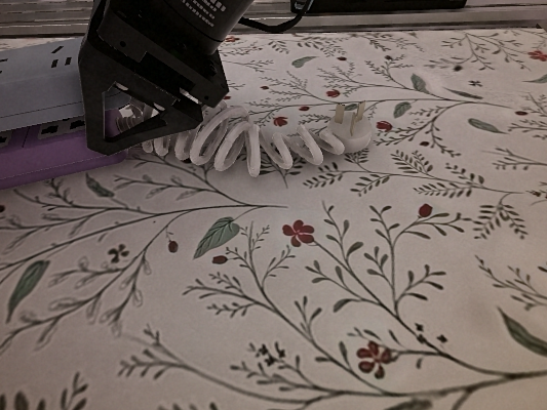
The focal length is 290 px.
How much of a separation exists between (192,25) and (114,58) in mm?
43

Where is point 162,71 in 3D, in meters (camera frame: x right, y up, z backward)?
(-0.062, 0.076, -0.163)

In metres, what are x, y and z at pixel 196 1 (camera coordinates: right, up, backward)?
(-0.038, 0.101, -0.144)

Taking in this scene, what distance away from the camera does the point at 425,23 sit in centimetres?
33.2

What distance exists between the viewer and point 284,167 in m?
0.188

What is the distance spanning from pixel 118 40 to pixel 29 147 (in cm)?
11.4

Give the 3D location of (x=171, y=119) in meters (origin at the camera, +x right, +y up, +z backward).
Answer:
(-0.060, 0.052, -0.174)

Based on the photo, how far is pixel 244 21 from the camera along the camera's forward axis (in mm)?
185

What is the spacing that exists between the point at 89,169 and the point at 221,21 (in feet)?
0.467

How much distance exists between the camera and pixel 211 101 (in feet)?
0.540

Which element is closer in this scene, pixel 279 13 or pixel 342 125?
pixel 342 125

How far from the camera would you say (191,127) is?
181mm

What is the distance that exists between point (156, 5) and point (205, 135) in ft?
0.228

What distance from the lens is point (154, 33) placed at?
139 mm

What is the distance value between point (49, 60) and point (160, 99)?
0.072 m

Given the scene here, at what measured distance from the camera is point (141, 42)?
0.433 feet

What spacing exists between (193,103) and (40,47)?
0.316 ft

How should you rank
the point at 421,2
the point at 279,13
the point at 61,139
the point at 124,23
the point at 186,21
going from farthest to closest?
the point at 279,13 → the point at 421,2 → the point at 61,139 → the point at 186,21 → the point at 124,23

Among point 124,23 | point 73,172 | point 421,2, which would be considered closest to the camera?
point 124,23

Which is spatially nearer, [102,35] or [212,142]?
[102,35]

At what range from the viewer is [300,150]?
199 millimetres

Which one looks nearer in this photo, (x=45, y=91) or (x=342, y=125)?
(x=45, y=91)

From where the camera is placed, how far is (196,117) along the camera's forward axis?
178mm
